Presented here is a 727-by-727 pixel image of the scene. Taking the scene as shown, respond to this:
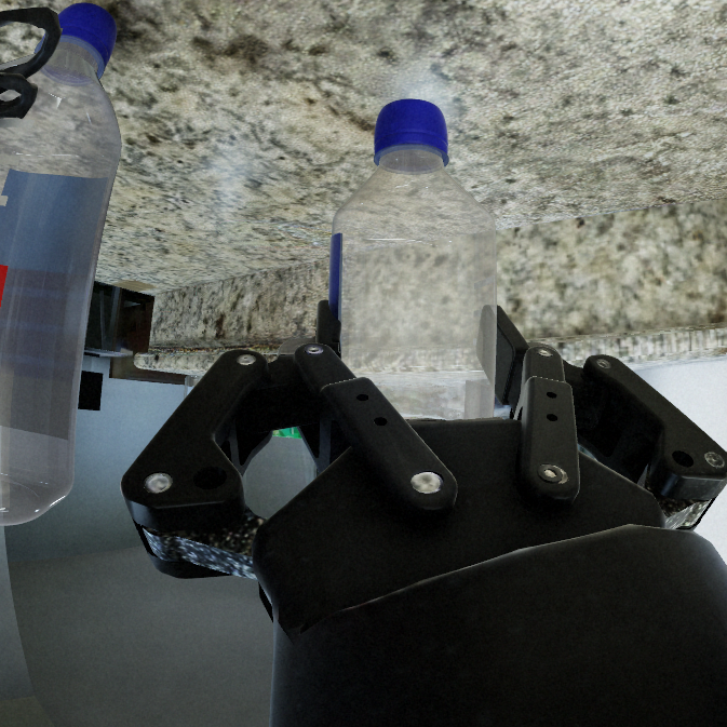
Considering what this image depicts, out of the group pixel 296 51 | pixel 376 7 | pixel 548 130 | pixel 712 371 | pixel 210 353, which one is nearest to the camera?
pixel 376 7

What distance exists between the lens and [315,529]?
0.07m

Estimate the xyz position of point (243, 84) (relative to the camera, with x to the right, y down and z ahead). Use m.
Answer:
(-0.055, -0.127, 0.165)

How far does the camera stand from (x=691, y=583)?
0.03 m

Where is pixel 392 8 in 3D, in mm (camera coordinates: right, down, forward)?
(13, -129, 120)

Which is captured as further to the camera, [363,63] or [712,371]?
[712,371]

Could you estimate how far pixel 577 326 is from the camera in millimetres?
294

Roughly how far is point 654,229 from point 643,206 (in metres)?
0.02

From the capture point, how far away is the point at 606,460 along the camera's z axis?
118 mm

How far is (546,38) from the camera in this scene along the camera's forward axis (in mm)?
127

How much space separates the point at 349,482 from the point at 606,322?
0.27 m

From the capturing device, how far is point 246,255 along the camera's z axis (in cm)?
41.9

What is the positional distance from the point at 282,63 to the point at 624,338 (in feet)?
0.89

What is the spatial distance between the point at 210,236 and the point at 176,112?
0.614 feet

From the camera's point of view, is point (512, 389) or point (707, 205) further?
point (707, 205)

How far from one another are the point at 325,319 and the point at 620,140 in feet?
0.64

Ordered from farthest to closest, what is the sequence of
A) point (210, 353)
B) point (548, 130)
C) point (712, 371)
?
point (210, 353) → point (712, 371) → point (548, 130)

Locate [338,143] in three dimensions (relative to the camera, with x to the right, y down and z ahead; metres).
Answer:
(-0.013, -0.121, 0.218)

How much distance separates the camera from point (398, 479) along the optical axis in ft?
0.24

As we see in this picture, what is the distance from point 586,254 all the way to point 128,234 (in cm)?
40.3

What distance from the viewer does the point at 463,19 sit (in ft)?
0.41

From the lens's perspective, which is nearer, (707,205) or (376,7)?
(376,7)

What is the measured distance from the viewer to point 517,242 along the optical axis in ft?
1.06
